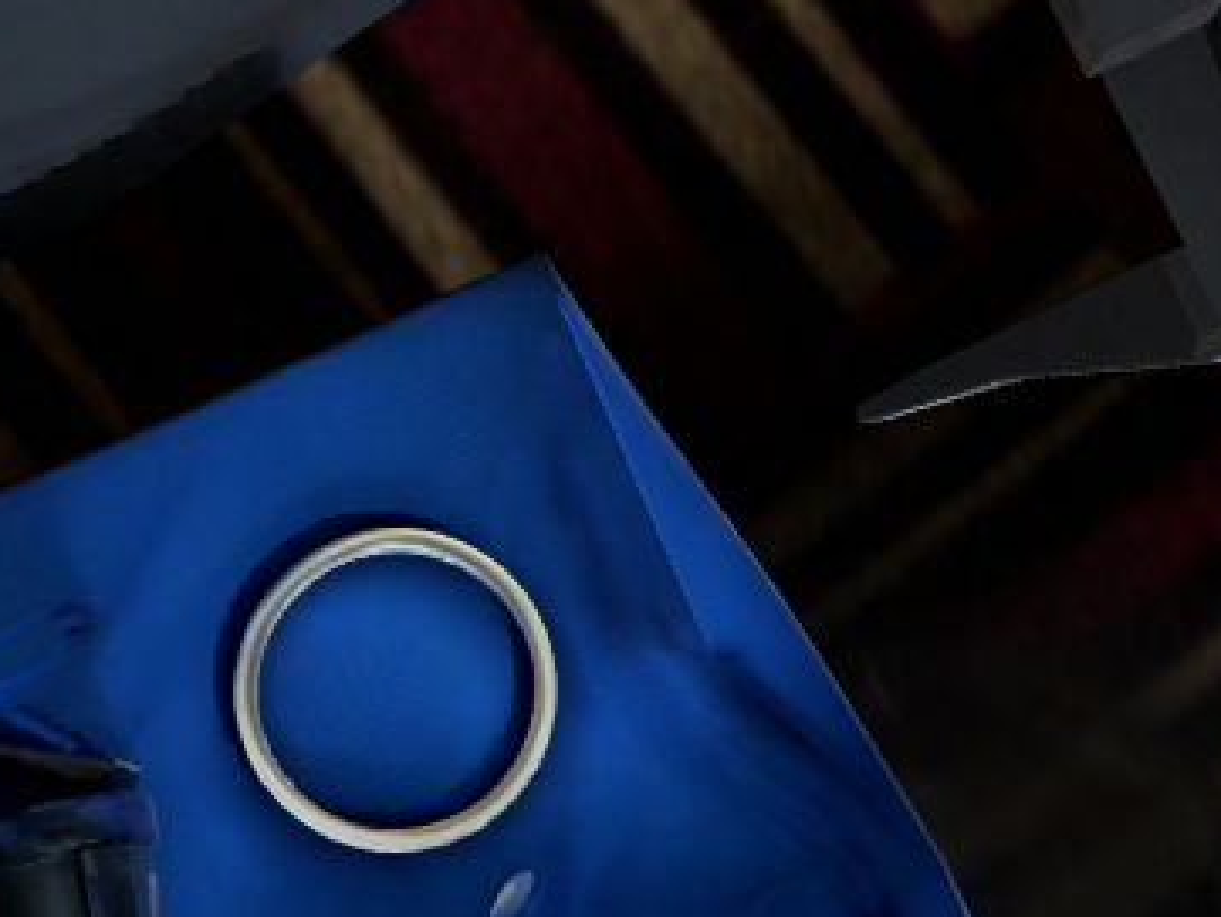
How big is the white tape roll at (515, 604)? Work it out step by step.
Physical size ≈ 9.1 cm
Edge pixels: (281, 804), (510, 575)
Size in the image = sqrt((510 - 281)^2 + (804 - 575)^2) = 324 px
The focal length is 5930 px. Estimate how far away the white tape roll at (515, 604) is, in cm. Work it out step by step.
Depth = focal length * physical size / size in the image = 5930 * 9.1 / 324 = 166.6 cm
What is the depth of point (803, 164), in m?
1.987
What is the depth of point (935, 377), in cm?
103.1
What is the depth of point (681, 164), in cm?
198.8
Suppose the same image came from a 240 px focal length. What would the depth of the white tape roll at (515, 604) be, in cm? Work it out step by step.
Depth = focal length * physical size / size in the image = 240 * 9.1 / 324 = 6.7 cm
